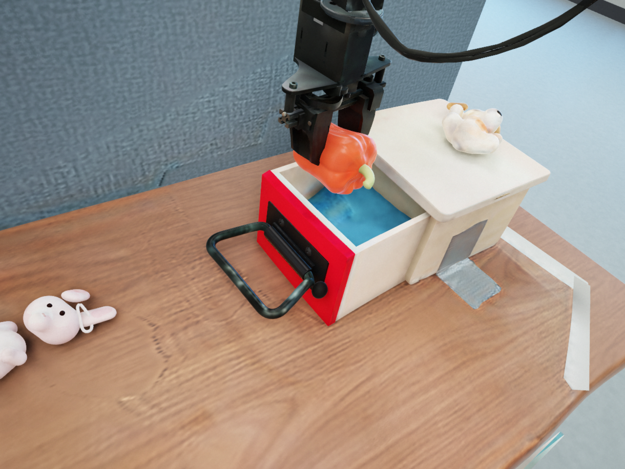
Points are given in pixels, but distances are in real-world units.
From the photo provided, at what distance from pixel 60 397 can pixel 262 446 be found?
0.478ft

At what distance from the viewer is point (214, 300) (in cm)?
40.5

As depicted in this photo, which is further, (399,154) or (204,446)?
(399,154)

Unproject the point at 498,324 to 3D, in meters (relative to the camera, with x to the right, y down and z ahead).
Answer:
(0.173, 0.083, 0.434)

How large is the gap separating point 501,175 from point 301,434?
28.3 cm

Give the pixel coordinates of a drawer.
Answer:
(355, 270)

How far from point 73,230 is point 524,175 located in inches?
16.69

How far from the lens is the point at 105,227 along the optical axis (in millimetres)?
446

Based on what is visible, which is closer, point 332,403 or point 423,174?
point 332,403

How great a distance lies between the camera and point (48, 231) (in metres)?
0.432

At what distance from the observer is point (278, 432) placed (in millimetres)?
332

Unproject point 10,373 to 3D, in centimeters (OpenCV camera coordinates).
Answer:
(-21.6, 10.0, 33.3)

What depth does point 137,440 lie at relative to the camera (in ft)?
1.031

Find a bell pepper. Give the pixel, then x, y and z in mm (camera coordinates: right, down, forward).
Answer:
(343,159), at (23, -54, 334)

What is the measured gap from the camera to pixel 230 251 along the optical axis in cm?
44.9

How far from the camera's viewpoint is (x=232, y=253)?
0.447 m

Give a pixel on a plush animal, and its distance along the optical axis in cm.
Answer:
(62, 321), 34.1 cm

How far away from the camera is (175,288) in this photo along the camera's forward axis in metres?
0.408

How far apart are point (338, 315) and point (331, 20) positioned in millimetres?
234

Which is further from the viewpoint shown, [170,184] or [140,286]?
[170,184]
